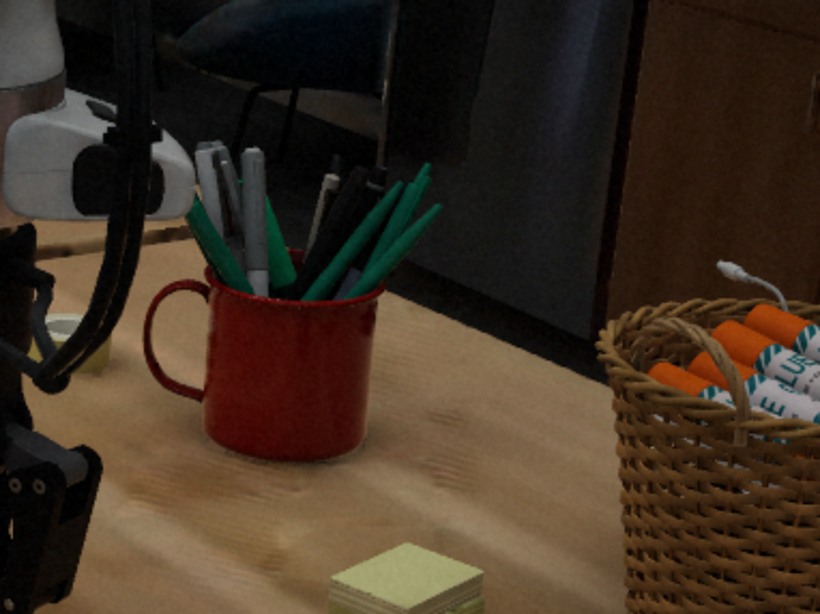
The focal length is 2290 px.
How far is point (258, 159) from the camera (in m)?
1.075
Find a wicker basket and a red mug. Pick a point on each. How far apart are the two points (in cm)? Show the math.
Wicker basket: pixel (651, 544), depth ≈ 87.9 cm
Red mug: pixel (247, 400), depth ≈ 106.4 cm
Offset across the image ≈ 15.9 cm
Depth offset = 106.4 - 87.9 = 18.5 cm
Distance = √(offset across the image² + depth offset²) = √(15.9² + 18.5²) = 24.4 cm
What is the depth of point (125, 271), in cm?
58.3
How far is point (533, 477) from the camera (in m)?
1.074
